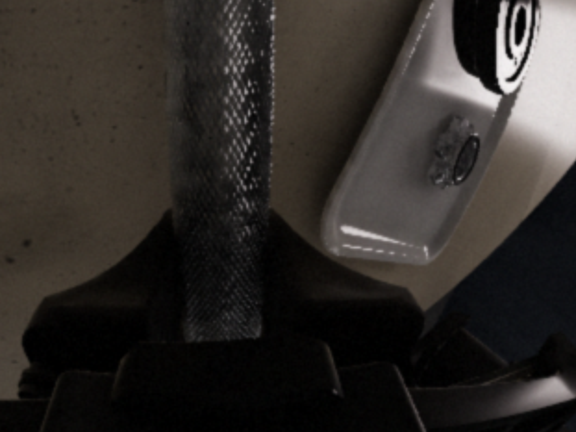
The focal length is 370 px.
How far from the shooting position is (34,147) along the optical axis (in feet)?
0.302

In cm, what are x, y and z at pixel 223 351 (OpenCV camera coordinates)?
(-0.6, 1.3, 3.3)

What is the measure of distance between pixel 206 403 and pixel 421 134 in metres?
0.215

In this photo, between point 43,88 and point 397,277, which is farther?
point 397,277

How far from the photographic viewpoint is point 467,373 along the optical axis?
39.0cm

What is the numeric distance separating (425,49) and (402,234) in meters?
0.133

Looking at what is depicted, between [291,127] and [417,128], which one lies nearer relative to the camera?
[291,127]

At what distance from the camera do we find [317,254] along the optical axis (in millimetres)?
92

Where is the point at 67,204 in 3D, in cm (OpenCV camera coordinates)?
(-7.2, -0.2, 10.8)

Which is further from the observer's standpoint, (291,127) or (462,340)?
(462,340)

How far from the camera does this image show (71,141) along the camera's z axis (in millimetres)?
99

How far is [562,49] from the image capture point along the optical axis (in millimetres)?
407

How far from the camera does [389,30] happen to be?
16.1cm

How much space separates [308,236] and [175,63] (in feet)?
0.460

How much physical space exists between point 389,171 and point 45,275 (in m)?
0.181

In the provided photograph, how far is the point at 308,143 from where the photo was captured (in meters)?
0.164

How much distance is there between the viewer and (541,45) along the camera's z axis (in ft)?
1.085
